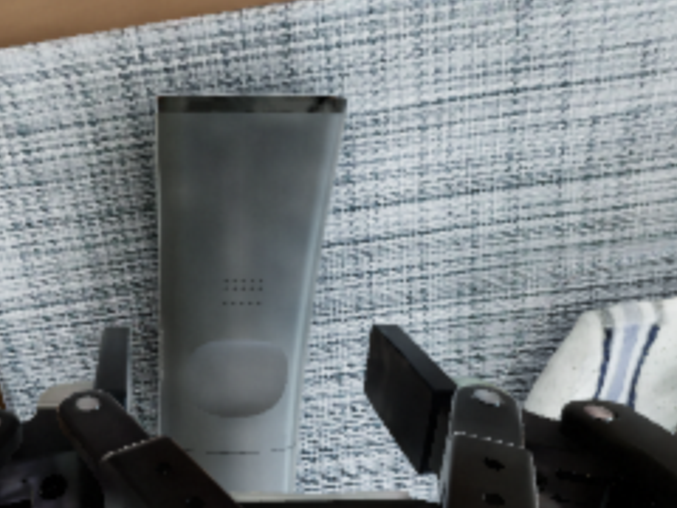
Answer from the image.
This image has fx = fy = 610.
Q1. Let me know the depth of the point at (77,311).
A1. Roughly 0.19 m.

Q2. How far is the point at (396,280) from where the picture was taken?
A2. Roughly 0.22 m.

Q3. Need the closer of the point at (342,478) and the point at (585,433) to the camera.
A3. The point at (585,433).

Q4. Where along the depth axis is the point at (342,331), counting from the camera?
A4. Roughly 0.22 m.

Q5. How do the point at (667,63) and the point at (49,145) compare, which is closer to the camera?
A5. The point at (49,145).

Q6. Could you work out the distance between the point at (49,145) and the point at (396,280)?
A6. Roughly 0.12 m.

